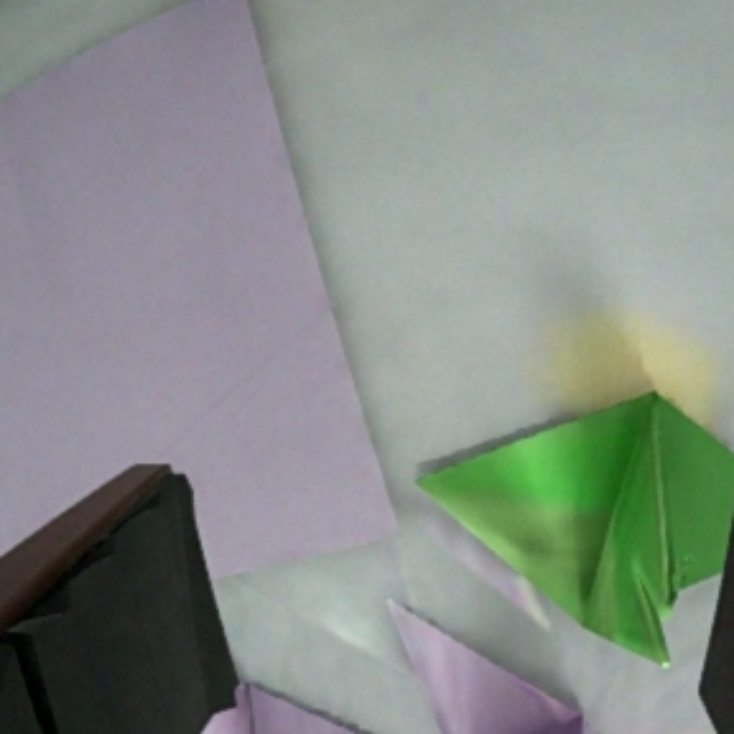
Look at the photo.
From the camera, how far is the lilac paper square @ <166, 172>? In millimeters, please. Estimated at 163 mm.
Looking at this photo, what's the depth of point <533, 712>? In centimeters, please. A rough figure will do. It's 18 cm away.
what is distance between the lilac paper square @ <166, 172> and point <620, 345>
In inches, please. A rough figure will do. Around 5 in, point to point.
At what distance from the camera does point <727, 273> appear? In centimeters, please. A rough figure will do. About 15 cm from the camera.
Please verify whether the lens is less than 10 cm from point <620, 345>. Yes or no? No
